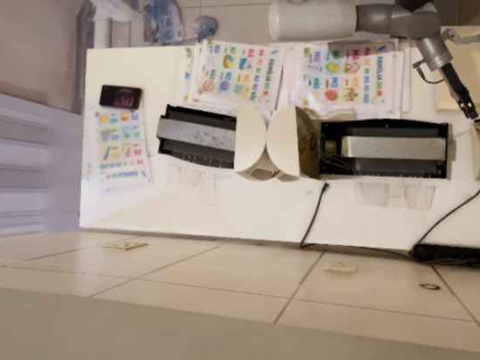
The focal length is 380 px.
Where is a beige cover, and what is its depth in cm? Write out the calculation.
Pixel: (294, 162)
Endpoints: (289, 105), (294, 175)
Span in pixels = sqrt((294 - 289)**2 + (175 - 105)**2) = 70 px
Real span ~ 16.0 cm
Distance from the camera = focal length * real span / span in pixels = 380 * 16.0 / 70 = 86.9 cm
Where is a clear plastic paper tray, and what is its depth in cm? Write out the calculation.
Pixel: (388, 189)
Endpoints: (354, 187), (420, 189)
Span in pixels = sqrt((420 - 354)**2 + (189 - 187)**2) = 66 px
Real span ~ 18.9 cm
Distance from the camera = focal length * real span / span in pixels = 380 * 18.9 / 66 = 108.8 cm
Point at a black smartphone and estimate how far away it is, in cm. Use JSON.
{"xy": [109, 95], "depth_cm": 136.1}
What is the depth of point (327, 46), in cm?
119.5
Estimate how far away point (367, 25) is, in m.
0.888
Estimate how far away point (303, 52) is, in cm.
121.1
